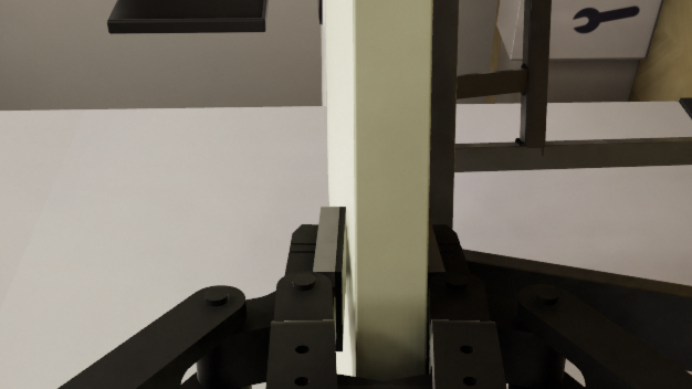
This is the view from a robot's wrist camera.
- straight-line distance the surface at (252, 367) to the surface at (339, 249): 0.04 m.
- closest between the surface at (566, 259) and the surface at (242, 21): The surface at (566, 259).
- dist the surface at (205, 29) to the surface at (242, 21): 0.09 m.
